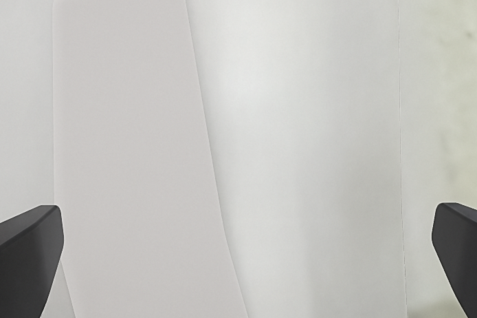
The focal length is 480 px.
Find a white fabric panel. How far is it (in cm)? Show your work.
Position in the image: (116, 203)
Opposite edges: (61, 262), (223, 225)
Size in the image = sqrt((223 - 61)^2 + (262 - 225)^2) = 166 px
Physical size ≈ 7.2 cm
Distance from the camera = focal length * physical size / size in the image = 480 * 7.2 / 166 = 20.8 cm
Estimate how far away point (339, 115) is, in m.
0.230
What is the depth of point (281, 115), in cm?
22.9
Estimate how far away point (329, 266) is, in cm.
21.4
